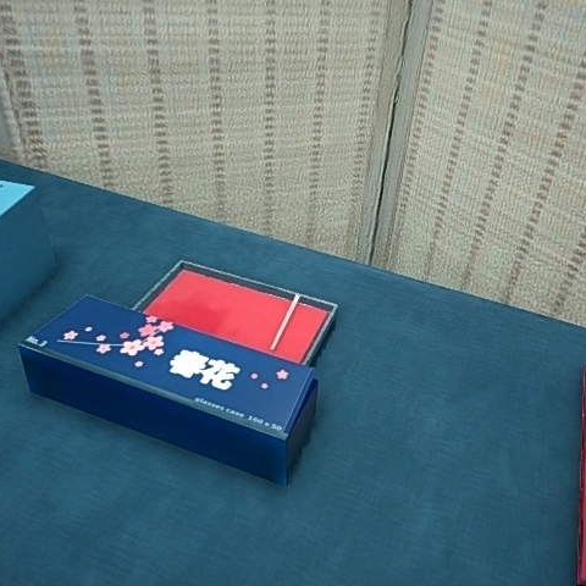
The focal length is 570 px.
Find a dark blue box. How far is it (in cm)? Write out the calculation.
Pixel: (175, 375)
Endpoints: (37, 329), (307, 430)
Apparent size = √((307 − 37)² + (430 − 329)²) = 288 px
Physical size ≈ 16.6 cm
Distance from the camera = focal length × physical size ÷ apparent size = 570 × 16.6 ÷ 288 = 32.9 cm
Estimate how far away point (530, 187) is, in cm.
65.9
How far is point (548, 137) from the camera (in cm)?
62.1
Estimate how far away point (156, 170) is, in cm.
69.2
